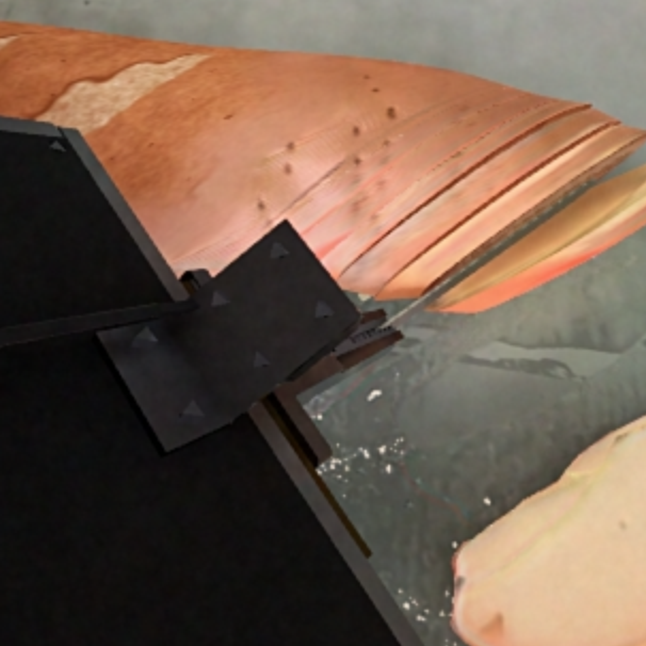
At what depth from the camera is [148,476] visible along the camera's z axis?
0.106m

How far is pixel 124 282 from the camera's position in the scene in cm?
13.1

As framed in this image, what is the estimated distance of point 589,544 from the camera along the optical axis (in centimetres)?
21.8

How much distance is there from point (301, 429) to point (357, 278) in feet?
0.349

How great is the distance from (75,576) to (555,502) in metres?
0.182

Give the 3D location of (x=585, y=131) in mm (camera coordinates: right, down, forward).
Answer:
(106, -80, 225)

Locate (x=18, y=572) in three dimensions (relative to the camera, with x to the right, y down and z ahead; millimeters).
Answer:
(-41, 32, 85)

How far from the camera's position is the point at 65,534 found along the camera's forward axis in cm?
9.2

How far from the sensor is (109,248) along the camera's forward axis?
5.31 inches

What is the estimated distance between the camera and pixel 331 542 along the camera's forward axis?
124mm

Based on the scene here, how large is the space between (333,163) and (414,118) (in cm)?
3.7

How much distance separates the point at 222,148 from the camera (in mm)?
220

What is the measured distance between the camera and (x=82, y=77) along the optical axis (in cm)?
21.5

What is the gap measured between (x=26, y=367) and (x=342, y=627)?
0.236ft

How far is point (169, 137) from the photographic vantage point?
218mm

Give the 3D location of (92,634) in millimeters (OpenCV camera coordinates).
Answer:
(-31, 40, 87)
